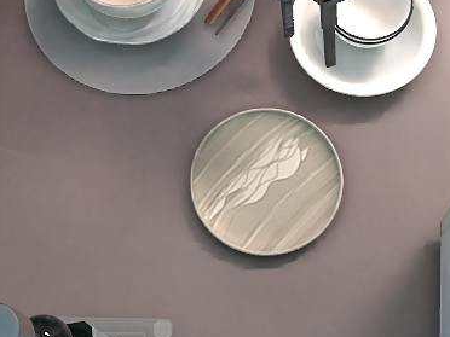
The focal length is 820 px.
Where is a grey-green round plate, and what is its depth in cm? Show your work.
Pixel: (290, 168)
Opposite edges: (212, 128), (319, 234)
Size in the image = sqrt((319 - 212)**2 + (234 - 128)**2) = 151 px
True size ~ 20.2 cm
Depth = focal length * true size / size in the image = 820 * 20.2 / 151 = 109.7 cm
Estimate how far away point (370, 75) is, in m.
1.126
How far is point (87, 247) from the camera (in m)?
1.092
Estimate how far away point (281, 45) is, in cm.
115.8
